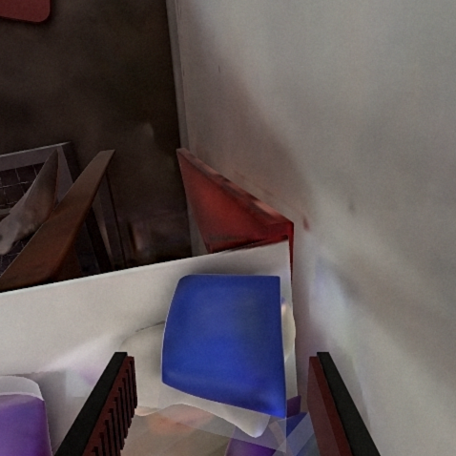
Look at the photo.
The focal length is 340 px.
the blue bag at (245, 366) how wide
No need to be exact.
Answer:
around 2 in
